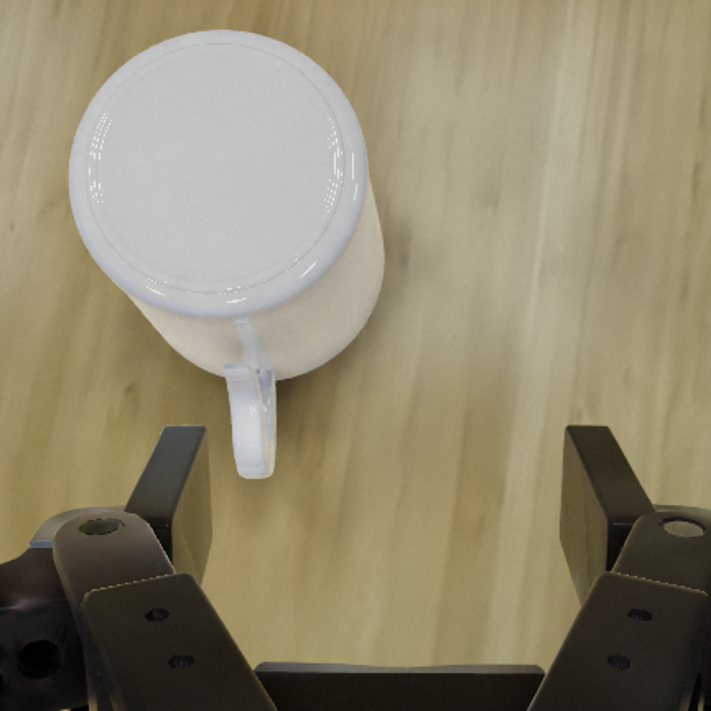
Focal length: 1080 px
Estimate the white cup's real width, not how big it looks in the image.
Roughly 0.060 metres

